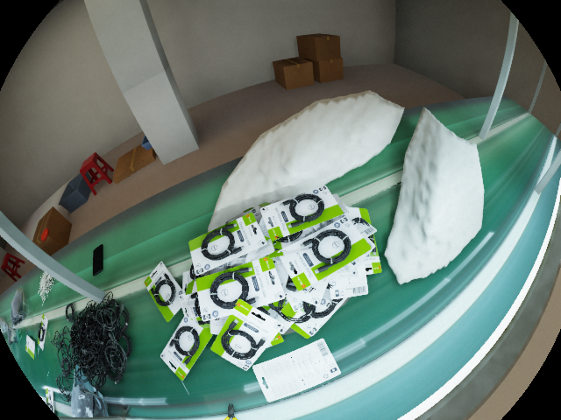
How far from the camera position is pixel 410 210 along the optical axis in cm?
53.1

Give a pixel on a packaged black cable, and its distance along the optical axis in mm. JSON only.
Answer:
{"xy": [228, 287], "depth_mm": 407}

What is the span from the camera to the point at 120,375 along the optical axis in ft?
1.16

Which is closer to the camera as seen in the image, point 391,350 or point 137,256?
point 391,350

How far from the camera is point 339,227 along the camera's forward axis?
455 millimetres

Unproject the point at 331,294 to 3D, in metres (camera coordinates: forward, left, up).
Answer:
(0.415, -0.110, -0.181)

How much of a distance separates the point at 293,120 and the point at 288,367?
857mm

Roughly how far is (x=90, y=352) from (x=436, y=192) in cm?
115.6

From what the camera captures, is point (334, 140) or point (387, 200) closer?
point (387, 200)

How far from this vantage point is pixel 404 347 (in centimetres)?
35.1

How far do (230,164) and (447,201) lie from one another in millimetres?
791

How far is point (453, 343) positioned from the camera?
317 mm

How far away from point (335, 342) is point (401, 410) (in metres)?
0.25

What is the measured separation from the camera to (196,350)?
0.40 m

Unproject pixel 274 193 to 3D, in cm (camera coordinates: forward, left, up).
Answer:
(65.6, 1.8, 5.1)

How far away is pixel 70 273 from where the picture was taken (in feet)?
1.32

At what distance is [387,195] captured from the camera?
2.063 feet

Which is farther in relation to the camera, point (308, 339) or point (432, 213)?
point (432, 213)

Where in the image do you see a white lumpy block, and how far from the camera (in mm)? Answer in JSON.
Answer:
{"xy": [420, 236], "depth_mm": 471}

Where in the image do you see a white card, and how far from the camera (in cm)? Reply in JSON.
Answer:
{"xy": [277, 374], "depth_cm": 37.3}
